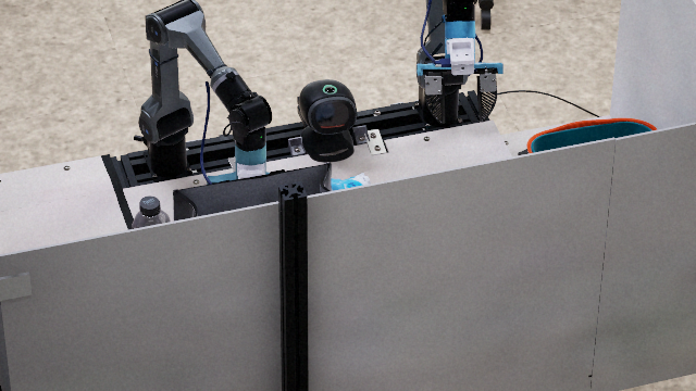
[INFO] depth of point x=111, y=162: 5.1 meters
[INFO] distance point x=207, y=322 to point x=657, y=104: 1.2 meters
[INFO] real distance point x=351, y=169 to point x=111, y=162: 0.5 meters
